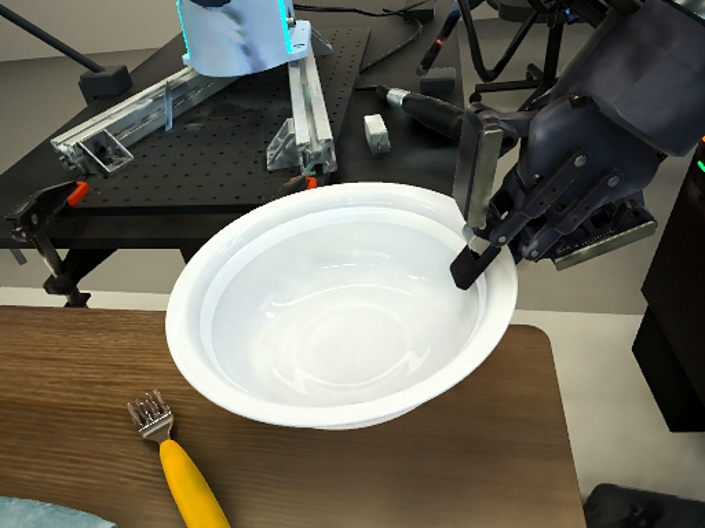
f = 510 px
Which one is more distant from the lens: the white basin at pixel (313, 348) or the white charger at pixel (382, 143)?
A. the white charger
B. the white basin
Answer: A
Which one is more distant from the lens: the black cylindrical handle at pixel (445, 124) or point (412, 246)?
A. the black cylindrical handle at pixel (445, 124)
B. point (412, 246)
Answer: A
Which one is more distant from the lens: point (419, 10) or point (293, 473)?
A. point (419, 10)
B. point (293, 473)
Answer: A
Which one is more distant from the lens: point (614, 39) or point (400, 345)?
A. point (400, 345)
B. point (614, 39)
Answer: A
